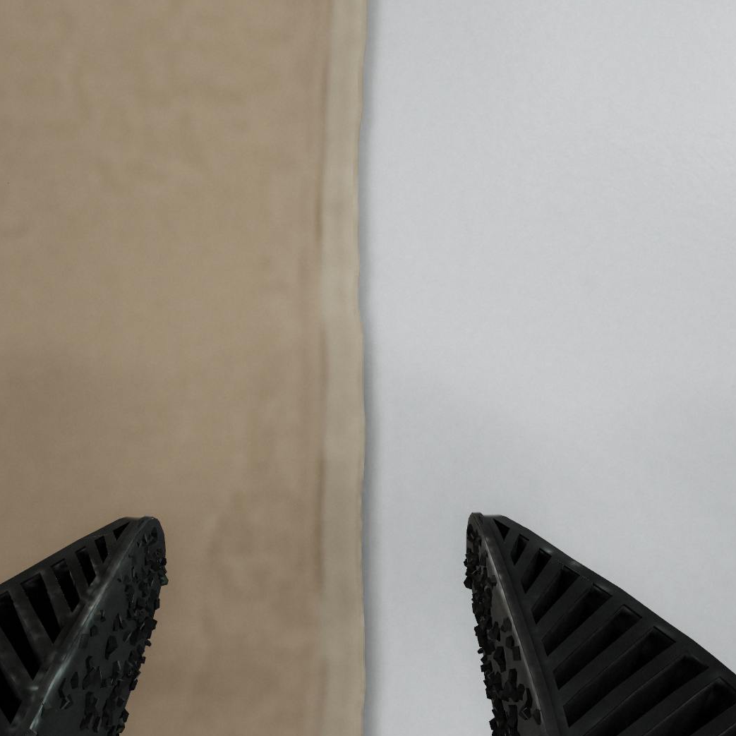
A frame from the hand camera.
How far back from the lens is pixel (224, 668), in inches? 5.8in
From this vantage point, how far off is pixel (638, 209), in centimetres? 16.9cm
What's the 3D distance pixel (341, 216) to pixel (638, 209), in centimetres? 6.6cm
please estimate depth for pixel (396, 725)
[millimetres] 149mm
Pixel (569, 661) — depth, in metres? 0.076m
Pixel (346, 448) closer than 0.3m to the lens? Yes
